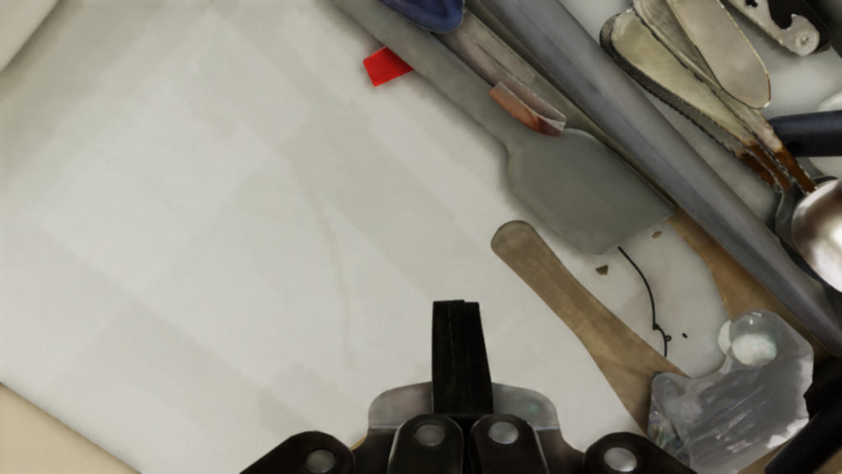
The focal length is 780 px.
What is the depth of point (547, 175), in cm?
42.5
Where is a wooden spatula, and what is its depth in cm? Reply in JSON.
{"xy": [529, 250], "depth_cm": 46.1}
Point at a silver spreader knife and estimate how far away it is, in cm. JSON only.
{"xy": [754, 92], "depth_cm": 37.6}
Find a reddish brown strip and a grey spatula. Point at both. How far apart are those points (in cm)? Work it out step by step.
Reddish brown strip: pixel (510, 103), depth ≈ 40.0 cm
Grey spatula: pixel (594, 220), depth ≈ 43.9 cm
Offset across the image ≈ 7.8 cm
Depth offset = 43.9 - 40.0 = 3.9 cm
Straight-line distance = √(offset across the image² + depth offset²) = √(7.8² + 3.9²) = 8.7 cm
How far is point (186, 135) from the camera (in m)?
0.427
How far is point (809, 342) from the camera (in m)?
0.488
